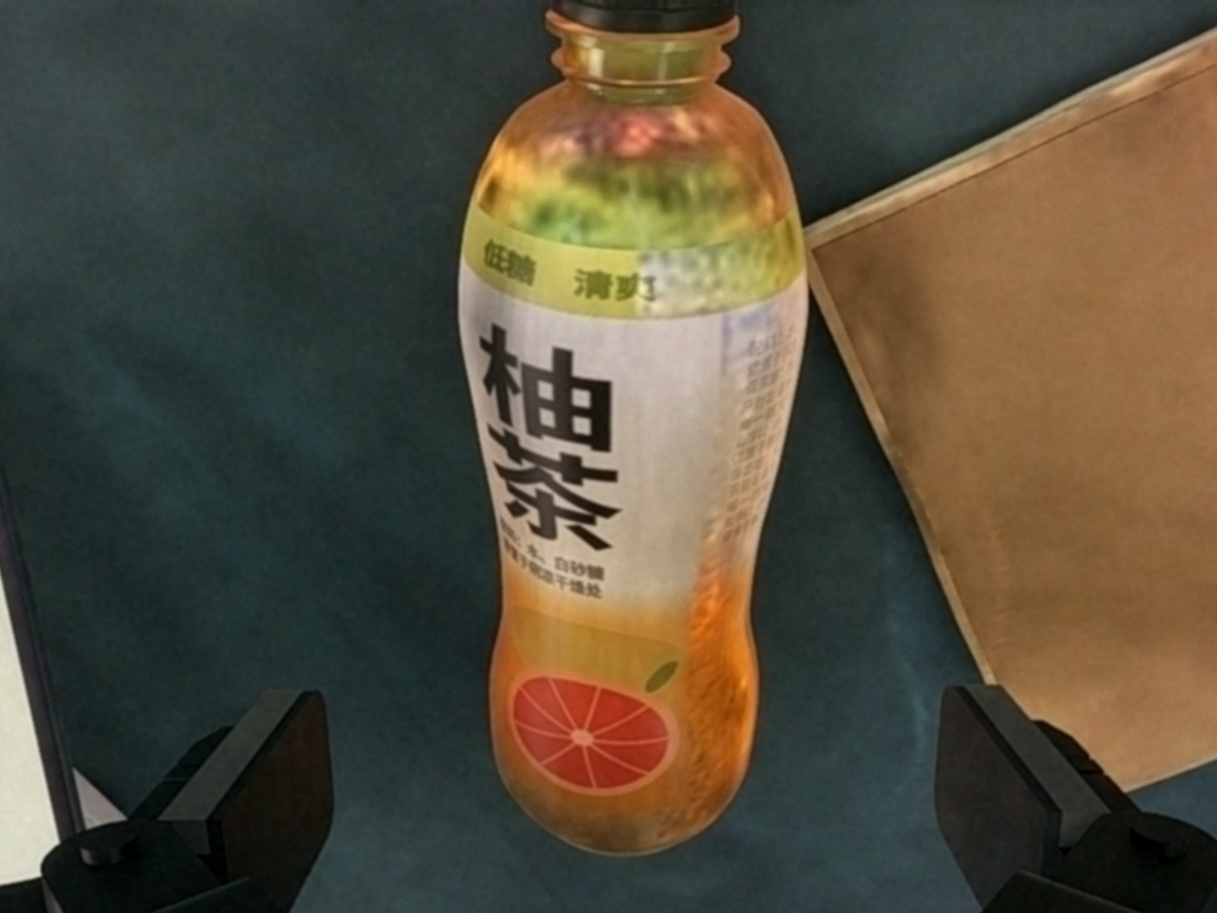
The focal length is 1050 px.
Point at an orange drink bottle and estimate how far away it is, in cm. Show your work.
Pixel: (659, 481)
Edges: (478, 430), (784, 439)
Size in pixels = sqrt((784 - 478)^2 + (439 - 430)^2) = 306 px
Physical size: about 5.9 cm
Distance from the camera = focal length * physical size / size in pixels = 1050 * 5.9 / 306 = 20.2 cm
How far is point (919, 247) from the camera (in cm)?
22.1
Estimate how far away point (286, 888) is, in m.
0.128
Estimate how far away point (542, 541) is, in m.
0.208
